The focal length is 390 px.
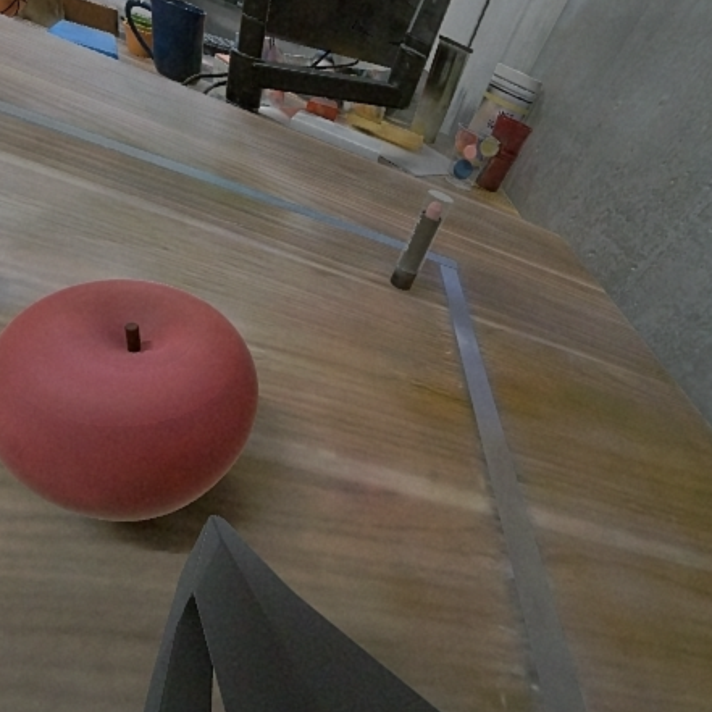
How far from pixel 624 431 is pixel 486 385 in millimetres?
110

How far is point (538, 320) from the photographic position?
36.8 centimetres

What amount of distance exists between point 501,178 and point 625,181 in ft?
1.138

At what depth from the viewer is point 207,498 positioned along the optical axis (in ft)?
0.501

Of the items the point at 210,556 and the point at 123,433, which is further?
the point at 123,433

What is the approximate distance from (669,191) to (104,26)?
99.2 cm

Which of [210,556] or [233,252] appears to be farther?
[233,252]

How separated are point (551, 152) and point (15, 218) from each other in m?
0.869

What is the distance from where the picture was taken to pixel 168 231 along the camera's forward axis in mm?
274

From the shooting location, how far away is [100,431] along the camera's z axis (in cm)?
9.5

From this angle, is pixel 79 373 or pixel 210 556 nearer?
pixel 210 556

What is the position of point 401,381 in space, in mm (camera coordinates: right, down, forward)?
(28, 16, 241)

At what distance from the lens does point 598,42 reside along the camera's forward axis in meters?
0.742

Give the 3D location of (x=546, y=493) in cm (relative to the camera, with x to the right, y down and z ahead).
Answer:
(10.4, 7.5, 21.4)

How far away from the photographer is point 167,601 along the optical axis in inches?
4.94

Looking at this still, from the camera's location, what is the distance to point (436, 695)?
0.431 ft

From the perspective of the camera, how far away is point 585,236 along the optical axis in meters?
0.594
